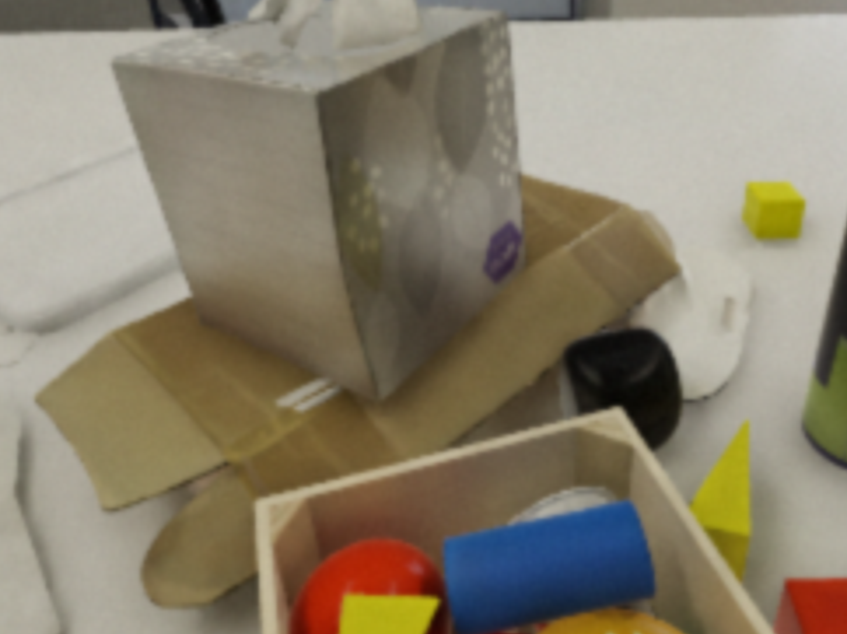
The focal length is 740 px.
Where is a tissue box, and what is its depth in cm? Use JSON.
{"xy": [390, 152], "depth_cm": 26.8}
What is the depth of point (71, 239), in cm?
50.4
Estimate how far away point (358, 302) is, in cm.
27.3
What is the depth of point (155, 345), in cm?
33.2
